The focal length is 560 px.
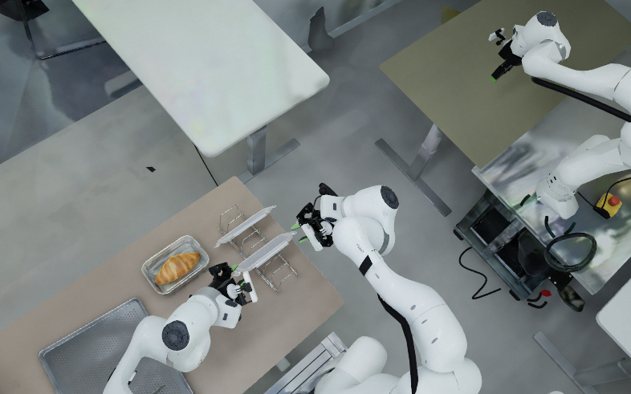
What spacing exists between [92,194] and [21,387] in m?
1.315

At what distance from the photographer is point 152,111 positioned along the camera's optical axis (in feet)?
10.016

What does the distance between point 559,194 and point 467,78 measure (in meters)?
0.634

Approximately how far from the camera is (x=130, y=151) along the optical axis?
2943 millimetres

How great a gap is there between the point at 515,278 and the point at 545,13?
4.530ft

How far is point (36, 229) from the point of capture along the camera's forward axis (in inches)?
107.45

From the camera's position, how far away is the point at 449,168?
3.065m

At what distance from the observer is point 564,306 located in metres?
2.781

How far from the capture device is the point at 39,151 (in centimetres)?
290.1

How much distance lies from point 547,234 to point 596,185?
35.2 cm

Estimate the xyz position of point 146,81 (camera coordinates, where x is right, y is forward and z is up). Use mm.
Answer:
(-635, 2137, 437)

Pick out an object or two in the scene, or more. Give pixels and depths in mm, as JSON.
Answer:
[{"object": "clear plastic lid", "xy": [286, 237], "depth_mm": 1793}, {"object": "metal baking tray", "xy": [46, 355], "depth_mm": 1700}, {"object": "silver metal container", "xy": [154, 265], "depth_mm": 1839}]

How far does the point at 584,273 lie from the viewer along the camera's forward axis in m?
2.104

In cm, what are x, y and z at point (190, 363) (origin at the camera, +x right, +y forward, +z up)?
(-29.9, 138.0, -39.9)

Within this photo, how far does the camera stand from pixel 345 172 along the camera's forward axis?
2.999 metres

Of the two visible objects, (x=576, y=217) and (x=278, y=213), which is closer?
(x=576, y=217)

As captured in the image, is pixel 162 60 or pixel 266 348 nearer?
pixel 266 348

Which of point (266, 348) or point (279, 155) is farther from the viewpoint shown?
point (279, 155)
